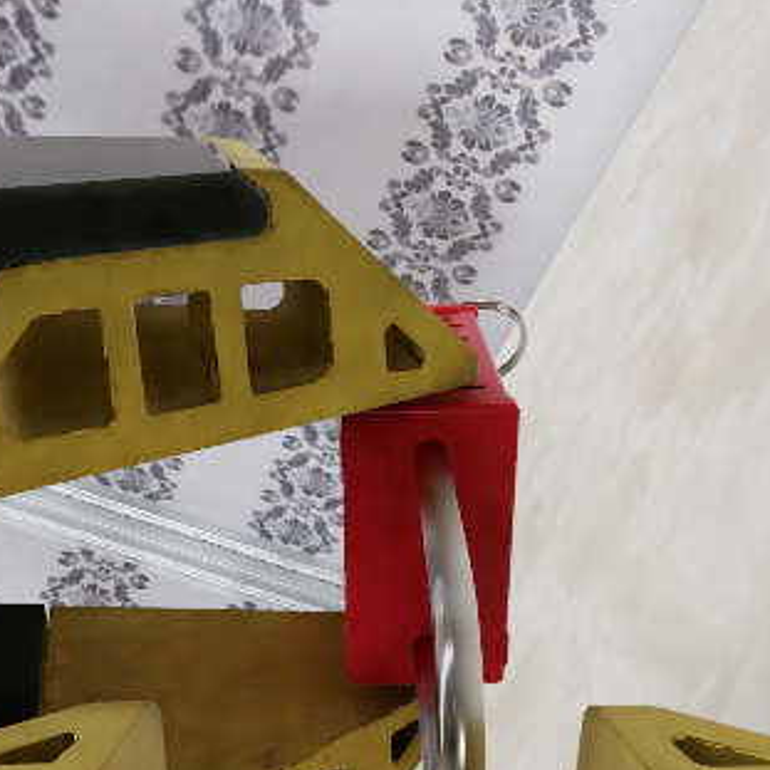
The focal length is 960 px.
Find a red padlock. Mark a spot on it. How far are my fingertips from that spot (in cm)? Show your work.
Where the fingertips would meet: pixel (377, 746), depth: about 8.1 cm
Red padlock: pixel (414, 570), depth: about 11.6 cm
Ahead = object depth - fingertip depth = 11.6 - 8.1 = 3.5 cm
Right of the fingertips: about 0.5 cm
Down from the fingertips: about -1.0 cm
Distance = sqrt(ahead^2 + right^2 + down^2) = sqrt(3.5^2 + 0.5^2 + (-1.0)^2) = 3.7 cm
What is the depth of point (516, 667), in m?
0.399
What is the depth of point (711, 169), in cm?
37.7
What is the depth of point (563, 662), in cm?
35.6
